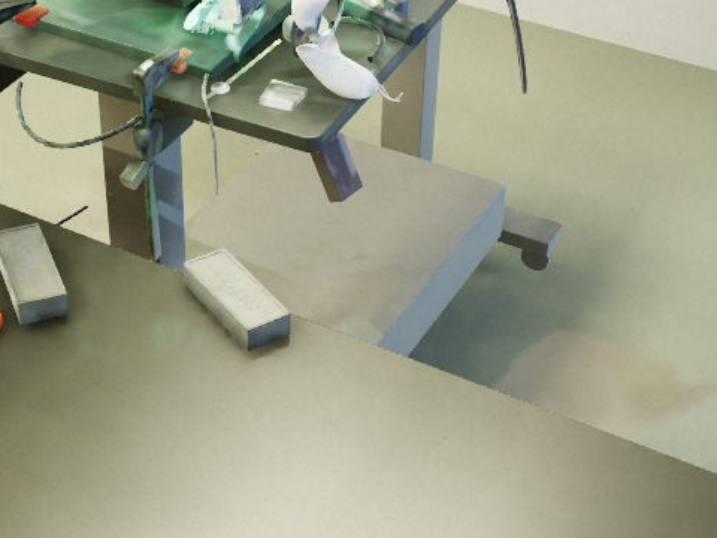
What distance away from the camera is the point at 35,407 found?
4.377 feet

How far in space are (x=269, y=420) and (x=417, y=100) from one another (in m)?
1.308

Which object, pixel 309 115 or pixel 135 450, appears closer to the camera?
pixel 135 450

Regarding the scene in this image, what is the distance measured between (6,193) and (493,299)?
976 millimetres

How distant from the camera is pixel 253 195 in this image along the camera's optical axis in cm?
247.5

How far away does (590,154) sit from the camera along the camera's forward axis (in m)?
3.031

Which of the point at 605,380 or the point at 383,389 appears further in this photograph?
the point at 605,380

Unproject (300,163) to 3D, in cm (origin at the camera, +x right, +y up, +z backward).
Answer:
(-10.0, 18.3, -255.4)

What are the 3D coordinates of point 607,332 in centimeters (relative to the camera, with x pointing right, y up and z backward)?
(43.6, -11.1, -258.2)

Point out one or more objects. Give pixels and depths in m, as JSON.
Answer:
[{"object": "white rounded gadget", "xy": [308, 41], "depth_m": 1.572}, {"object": "rectangular block", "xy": [229, 304], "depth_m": 1.419}]

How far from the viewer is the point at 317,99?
1.583 metres

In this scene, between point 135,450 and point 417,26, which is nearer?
point 135,450

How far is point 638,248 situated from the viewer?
9.120 feet

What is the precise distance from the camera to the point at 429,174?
99.98 inches

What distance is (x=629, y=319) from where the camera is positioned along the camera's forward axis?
2.614 metres

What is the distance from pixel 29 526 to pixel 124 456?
0.109 meters

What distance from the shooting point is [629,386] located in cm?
247.3

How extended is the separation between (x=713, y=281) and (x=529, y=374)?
17.70 inches
